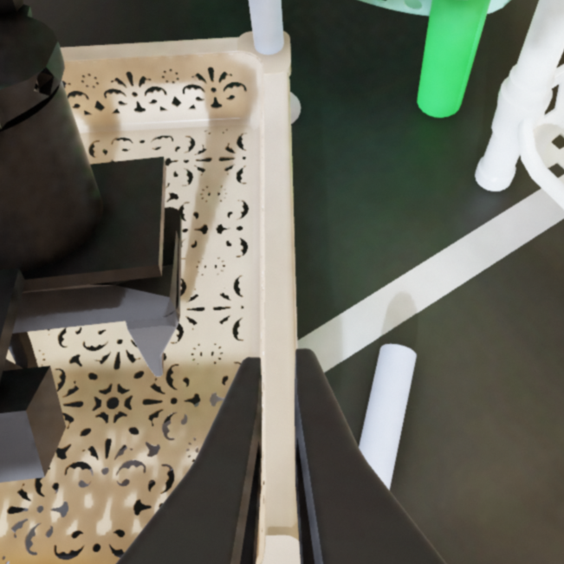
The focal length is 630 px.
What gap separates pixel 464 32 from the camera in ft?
1.14

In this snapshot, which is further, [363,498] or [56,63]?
[56,63]

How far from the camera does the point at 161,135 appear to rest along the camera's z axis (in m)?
0.41

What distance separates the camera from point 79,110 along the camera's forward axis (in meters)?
0.41

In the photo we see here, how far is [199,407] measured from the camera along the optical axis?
12.83 inches

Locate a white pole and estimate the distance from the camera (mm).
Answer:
(379, 434), 301 mm

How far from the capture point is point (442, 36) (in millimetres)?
355

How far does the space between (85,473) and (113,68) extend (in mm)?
235

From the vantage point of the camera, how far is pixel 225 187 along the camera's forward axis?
15.35 inches

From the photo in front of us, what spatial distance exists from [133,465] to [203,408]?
4.4 centimetres

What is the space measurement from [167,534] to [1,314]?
0.13m

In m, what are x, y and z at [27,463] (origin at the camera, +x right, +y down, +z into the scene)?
(-0.070, 0.050, 0.173)

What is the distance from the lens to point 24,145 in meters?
0.19

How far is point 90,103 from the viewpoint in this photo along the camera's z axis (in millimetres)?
403

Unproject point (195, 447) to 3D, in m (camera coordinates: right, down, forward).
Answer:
(-0.043, 0.083, 0.317)

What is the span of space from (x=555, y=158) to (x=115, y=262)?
0.25 m

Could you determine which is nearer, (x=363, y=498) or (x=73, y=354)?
(x=363, y=498)

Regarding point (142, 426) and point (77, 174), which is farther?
point (142, 426)
